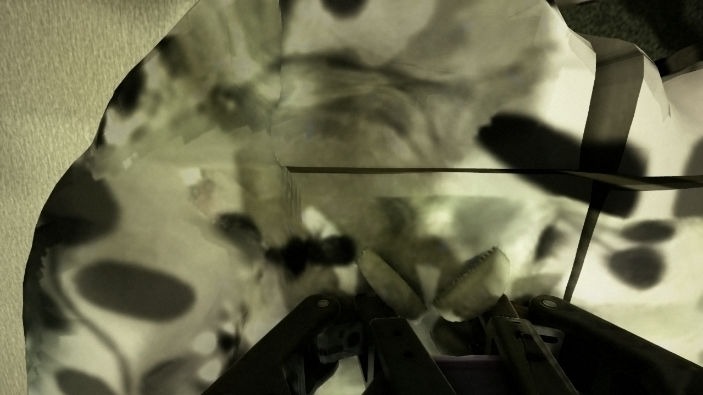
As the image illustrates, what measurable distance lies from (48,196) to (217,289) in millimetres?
927

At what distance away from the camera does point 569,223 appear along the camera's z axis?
0.120 meters

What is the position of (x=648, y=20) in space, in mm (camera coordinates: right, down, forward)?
(248, -148, 257)

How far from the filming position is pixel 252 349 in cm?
8.8

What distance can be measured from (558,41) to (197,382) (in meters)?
0.189

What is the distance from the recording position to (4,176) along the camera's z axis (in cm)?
73.5

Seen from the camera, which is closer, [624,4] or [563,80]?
[563,80]

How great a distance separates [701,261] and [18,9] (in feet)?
3.385

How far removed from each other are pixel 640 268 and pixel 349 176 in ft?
0.399

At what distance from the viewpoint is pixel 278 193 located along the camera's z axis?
122mm

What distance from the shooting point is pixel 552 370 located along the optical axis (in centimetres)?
7.4

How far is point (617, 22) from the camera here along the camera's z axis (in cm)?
25.6

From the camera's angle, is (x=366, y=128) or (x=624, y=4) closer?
(x=366, y=128)

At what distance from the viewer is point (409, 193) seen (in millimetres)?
114

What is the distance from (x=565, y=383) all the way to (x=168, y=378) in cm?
14.6

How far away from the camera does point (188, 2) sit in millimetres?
624

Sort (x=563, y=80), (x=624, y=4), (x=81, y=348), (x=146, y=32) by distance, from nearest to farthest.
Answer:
1. (x=563, y=80)
2. (x=81, y=348)
3. (x=624, y=4)
4. (x=146, y=32)

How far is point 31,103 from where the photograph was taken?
0.681 metres

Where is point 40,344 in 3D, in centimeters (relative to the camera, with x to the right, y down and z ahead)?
(-12.4, 5.9, 12.3)

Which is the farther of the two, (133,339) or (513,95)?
(133,339)

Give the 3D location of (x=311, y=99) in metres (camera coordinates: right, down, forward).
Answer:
(-0.014, -0.036, 0.111)

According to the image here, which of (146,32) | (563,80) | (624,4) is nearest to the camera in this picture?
(563,80)
